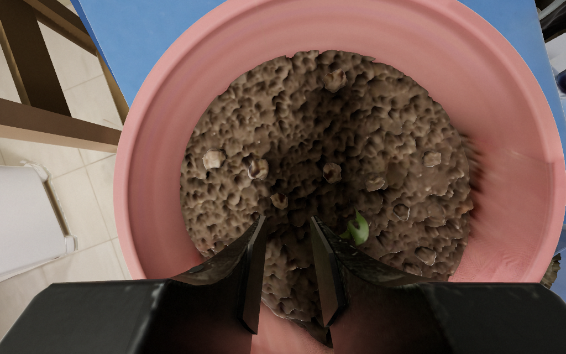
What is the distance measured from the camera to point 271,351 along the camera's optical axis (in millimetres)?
181

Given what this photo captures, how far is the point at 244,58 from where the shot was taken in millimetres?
160

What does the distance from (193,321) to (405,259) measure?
0.694ft

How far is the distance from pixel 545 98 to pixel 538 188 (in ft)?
0.201

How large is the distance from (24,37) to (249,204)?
2.288 feet

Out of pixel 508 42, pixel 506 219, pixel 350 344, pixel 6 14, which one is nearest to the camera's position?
pixel 350 344

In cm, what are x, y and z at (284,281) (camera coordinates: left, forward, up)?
(-0.1, 19.4, -10.4)

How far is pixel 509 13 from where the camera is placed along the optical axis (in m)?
0.240

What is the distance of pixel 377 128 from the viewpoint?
0.586 feet

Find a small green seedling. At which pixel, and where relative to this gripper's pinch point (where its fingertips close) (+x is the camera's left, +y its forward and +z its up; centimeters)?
(364, 232), offset (-7.3, 4.2, -2.5)

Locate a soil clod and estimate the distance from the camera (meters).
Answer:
(262, 166), 0.168 meters

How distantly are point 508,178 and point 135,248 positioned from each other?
29.5 cm

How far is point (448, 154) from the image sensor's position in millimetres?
177

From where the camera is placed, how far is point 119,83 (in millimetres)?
252

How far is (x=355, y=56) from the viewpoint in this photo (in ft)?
0.568

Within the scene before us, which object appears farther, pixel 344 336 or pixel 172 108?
pixel 172 108

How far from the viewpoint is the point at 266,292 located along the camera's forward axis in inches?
8.06

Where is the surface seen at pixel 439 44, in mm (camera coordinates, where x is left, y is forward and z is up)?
(-113, 141, 96)

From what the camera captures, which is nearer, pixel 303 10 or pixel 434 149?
pixel 303 10
